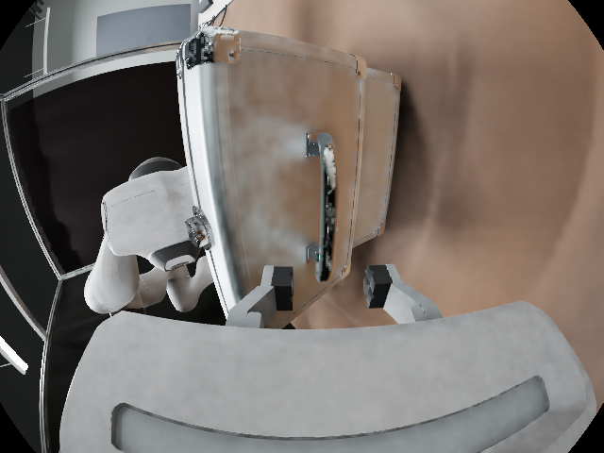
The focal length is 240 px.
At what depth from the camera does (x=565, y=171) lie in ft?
0.436

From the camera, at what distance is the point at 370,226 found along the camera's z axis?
350mm

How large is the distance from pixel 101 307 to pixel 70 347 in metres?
0.817

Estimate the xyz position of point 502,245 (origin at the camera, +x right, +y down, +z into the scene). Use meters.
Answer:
(0.243, 0.023, 0.221)

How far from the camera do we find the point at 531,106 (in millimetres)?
144

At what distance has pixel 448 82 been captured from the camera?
216 millimetres

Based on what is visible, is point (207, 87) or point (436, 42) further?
point (436, 42)

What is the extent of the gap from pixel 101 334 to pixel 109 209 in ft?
0.626

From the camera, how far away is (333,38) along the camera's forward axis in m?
0.328

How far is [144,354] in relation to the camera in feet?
0.201

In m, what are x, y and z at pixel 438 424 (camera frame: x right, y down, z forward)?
(0.039, 0.056, 0.044)

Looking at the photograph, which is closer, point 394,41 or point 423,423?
point 423,423

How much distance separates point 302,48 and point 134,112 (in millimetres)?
1333

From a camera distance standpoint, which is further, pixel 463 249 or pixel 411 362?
pixel 463 249

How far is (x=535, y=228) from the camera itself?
0.179 metres

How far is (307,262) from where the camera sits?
0.212 metres

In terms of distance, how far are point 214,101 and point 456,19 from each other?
0.297m

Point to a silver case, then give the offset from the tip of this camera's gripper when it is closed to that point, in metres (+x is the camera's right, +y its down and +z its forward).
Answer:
(296, 182), offset (-0.019, -0.057, 0.040)
